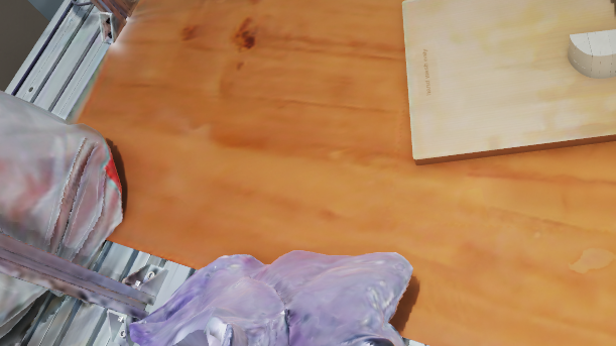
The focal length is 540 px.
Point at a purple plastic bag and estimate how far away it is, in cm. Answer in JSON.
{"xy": [333, 304], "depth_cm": 44.3}
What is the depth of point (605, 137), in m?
0.575
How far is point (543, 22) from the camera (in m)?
0.648
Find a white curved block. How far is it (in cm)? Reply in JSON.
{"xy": [605, 49], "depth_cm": 57.9}
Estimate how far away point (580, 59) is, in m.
0.594
